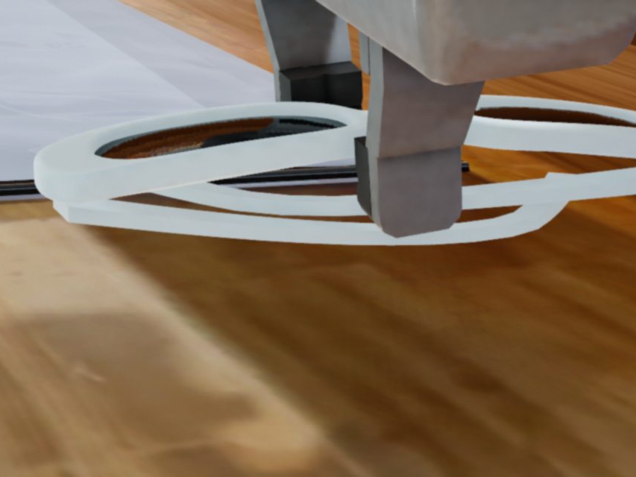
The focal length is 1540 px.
How far do you reckon the white rectangular sunglasses seen at 217,148 is from pixel 262,118 (centimetres)? Digits only.
3.2
Relative to the camera, is pixel 429,105 farther off than pixel 584,184?
No.
Depth of the white rectangular sunglasses seen at 217,148 from the viewer (centimetres)? Digits only.
31.0
Let me know the depth of pixel 426,200. [centimetres] Digits only.
30.9
What is the Euclidean distance between pixel 426,200 and pixel 266,117 (centimetres)? Digits only.
5.0
